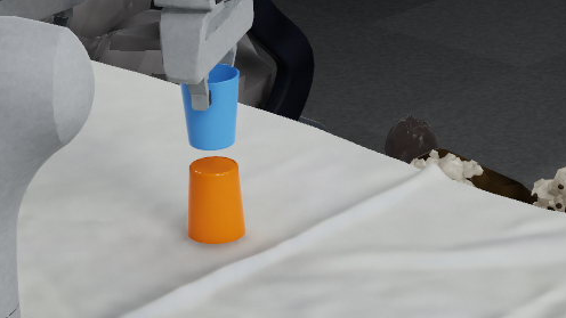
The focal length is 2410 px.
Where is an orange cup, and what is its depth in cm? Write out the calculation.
Position in the image: (205, 181)
Edge pixels: (216, 156), (216, 243)
Apparent span = 243 − 156 = 87 px
True span ≈ 9.6 cm
Distance from the camera = focal length × true span ÷ apparent span = 2410 × 9.6 ÷ 87 = 265.9 cm
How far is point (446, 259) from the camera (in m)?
2.511
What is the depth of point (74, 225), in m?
2.639
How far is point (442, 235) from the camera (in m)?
2.575
